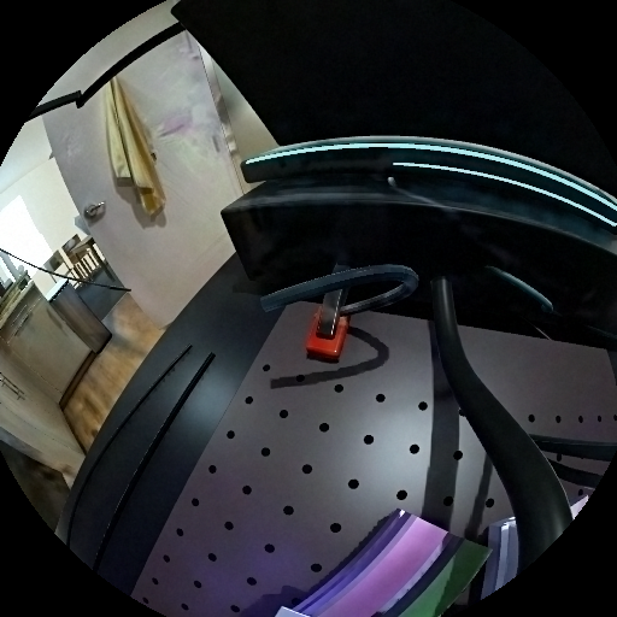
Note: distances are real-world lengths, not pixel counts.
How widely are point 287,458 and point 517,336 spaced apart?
0.17 m

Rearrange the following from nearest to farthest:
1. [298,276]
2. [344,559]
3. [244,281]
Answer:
[344,559], [298,276], [244,281]

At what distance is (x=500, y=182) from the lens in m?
0.12

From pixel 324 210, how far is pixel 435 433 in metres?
0.15

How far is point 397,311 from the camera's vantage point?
184 mm

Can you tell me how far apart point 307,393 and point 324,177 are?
0.600 feet

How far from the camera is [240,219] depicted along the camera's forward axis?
0.600 ft

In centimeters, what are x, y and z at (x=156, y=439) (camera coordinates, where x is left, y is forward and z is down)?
(11.6, 13.2, 10.0)

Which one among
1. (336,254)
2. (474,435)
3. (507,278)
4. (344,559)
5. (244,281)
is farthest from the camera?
(244,281)

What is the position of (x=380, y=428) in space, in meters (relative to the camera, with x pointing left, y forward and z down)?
(-0.038, 0.110, 0.064)

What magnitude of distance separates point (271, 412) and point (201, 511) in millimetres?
78

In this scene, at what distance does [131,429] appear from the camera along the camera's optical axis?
14.4cm

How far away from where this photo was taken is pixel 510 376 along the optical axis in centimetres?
10.6

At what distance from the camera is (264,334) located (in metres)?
0.19

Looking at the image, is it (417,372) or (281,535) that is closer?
(281,535)

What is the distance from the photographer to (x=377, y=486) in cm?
8.8

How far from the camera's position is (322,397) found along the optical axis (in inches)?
5.13

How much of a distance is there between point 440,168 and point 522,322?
141mm

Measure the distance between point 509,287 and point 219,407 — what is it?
0.23 m

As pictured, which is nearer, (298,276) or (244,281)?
(298,276)

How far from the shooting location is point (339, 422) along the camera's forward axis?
0.385ft

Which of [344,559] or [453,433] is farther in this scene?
[453,433]

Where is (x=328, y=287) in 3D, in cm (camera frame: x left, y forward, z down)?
(-0.8, 9.2, -0.8)
